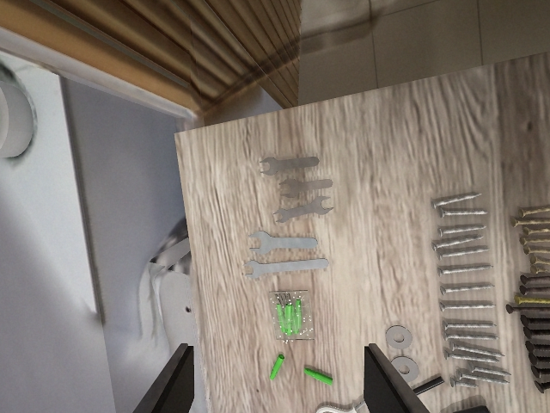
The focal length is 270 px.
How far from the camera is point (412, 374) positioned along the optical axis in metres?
0.245

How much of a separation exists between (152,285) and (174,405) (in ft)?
0.704

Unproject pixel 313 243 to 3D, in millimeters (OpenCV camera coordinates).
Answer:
(36, 35, 260)

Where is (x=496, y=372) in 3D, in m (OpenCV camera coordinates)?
(0.181, 0.136, 0.225)

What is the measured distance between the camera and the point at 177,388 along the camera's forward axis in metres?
0.116

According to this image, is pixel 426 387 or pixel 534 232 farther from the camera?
pixel 426 387

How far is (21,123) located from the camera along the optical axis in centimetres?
23.3

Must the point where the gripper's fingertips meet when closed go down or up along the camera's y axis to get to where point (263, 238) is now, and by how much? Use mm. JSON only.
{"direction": "up", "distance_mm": 53}

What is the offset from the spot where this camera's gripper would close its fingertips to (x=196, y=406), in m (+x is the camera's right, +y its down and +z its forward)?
(-0.093, 0.145, 0.170)

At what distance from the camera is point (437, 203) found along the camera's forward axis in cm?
22.5

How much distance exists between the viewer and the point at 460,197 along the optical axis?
221 millimetres

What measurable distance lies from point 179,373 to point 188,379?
0.017 metres

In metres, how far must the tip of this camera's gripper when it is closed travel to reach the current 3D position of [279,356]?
0.151

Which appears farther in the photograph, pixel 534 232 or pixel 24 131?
pixel 24 131

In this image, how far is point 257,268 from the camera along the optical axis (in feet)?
0.914

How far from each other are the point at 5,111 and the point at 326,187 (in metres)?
0.280

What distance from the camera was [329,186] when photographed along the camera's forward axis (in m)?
0.251

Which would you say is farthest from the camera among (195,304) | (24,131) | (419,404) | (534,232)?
(195,304)

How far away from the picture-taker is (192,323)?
0.982ft

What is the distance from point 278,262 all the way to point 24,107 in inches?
10.59

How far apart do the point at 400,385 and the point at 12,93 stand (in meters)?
0.347

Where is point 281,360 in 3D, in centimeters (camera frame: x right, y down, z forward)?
(0.6, 15.7, 27.6)

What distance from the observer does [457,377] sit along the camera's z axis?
0.233 m

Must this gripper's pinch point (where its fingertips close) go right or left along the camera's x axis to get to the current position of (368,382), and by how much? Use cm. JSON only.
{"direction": "right", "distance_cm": 4.5}

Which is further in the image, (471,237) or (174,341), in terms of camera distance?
(174,341)

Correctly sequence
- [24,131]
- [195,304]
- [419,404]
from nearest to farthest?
[419,404], [24,131], [195,304]

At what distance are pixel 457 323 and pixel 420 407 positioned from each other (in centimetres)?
16.7
